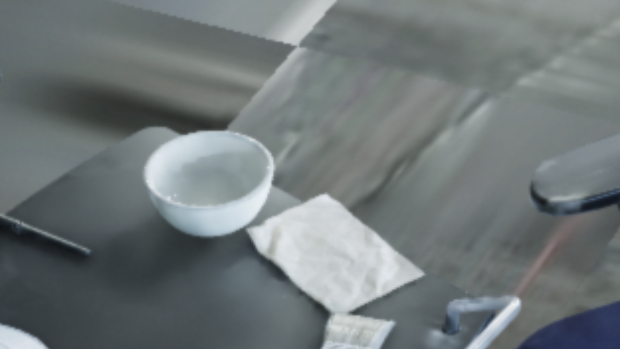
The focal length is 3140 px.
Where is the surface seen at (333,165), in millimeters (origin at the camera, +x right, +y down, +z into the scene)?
(34, -13, 4441)

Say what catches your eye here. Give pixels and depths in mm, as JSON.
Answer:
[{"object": "wrinkled off-white sheet", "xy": [321, 229], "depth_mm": 3163}, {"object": "white bowl", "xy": [205, 203], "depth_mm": 3205}, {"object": "pen", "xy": [64, 242], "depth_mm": 3164}]

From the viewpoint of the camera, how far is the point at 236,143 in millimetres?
3202

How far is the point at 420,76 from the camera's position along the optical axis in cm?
459.9

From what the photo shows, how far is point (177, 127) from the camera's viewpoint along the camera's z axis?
178.60 inches

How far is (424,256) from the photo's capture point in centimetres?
426.5

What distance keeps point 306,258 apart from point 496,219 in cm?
121.8

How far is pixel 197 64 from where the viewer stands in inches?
183.46

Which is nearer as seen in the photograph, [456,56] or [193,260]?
[193,260]

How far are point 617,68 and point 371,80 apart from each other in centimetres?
35.9

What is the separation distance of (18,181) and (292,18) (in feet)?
1.761

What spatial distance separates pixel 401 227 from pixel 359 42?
45.0 centimetres

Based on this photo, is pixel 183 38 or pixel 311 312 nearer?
pixel 311 312

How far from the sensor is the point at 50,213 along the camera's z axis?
3220 mm

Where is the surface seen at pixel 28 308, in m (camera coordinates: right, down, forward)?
(-0.278, 0.132, 3.100)

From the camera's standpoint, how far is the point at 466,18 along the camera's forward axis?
470.9cm

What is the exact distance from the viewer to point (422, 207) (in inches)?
171.33

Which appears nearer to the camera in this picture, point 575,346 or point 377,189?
point 575,346
